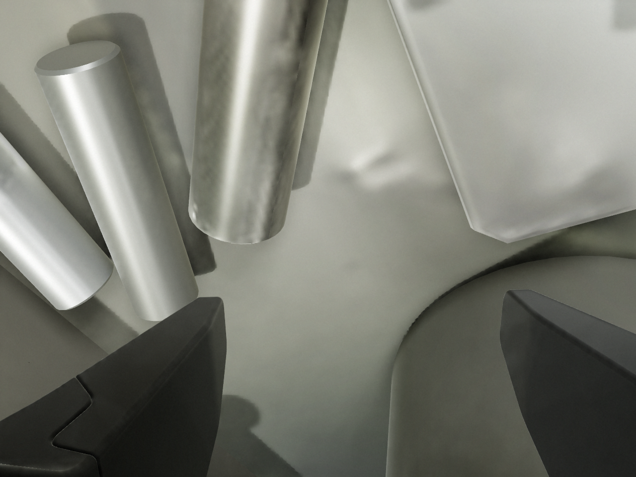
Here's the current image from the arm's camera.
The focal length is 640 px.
depth excess of the surface at (247,328) over the surface at (31,92) = 5.7 centimeters
Euclidean the surface at (356,308)–the surface at (50,17) = 15.6 centimeters
range the surface at (348,425) to the surface at (31,92) = 20.5 centimeters
distance camera to the surface at (356,308) = 26.8 centimeters
